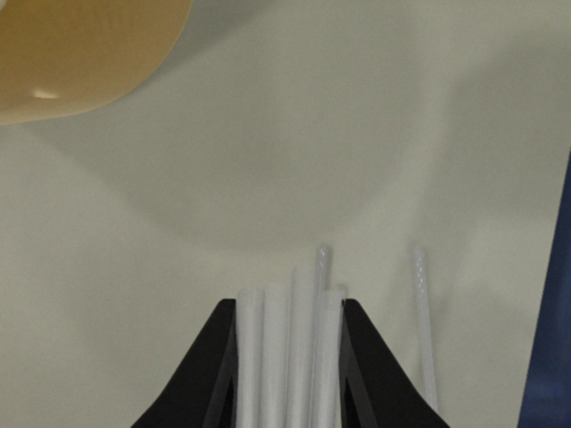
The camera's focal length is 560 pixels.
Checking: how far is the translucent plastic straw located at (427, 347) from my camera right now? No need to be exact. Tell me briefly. That's 0.27 m.
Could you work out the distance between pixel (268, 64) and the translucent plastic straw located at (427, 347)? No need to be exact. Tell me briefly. roughly 0.15 m
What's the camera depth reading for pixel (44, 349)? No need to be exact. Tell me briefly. Depth: 0.28 m.
